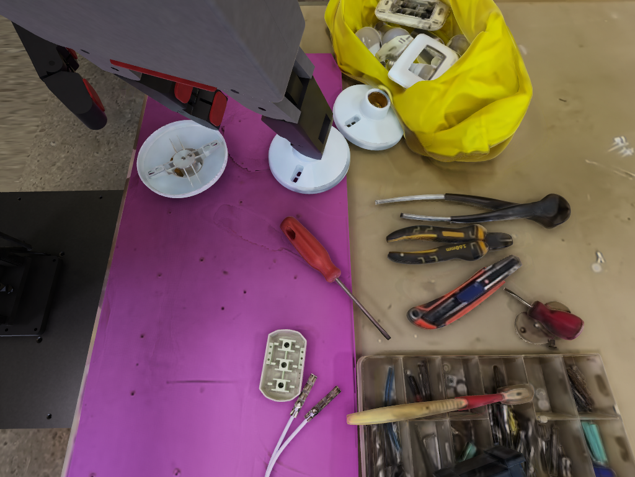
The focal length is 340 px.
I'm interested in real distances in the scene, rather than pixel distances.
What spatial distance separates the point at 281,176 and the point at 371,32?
27.3 cm

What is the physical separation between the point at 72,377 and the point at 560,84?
1.03 m

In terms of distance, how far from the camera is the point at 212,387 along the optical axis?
0.38 m

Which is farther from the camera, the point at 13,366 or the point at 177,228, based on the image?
the point at 13,366

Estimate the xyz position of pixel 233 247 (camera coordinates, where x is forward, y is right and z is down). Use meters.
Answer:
(0.433, -0.106, 0.011)

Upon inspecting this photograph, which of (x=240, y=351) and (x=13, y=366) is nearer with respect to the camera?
(x=240, y=351)

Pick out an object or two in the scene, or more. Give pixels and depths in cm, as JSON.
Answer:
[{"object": "utility knife", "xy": [471, 295], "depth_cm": 41.1}, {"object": "white lamp holder", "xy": [368, 100], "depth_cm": 47.2}, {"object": "electrical wiring", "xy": [320, 407], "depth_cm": 36.2}]

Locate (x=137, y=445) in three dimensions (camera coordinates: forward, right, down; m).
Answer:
(0.356, -0.187, 0.214)

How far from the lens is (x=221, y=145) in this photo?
1.485ft

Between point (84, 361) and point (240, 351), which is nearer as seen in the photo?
point (240, 351)

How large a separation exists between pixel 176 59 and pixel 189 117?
0.21 meters

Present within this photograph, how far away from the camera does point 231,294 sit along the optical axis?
41.2 cm

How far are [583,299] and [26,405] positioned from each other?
3.158 ft

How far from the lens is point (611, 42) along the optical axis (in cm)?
57.9

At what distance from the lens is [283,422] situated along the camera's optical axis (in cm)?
36.2

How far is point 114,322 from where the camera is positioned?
402mm

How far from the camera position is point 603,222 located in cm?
46.2

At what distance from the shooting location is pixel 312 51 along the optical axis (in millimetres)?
578
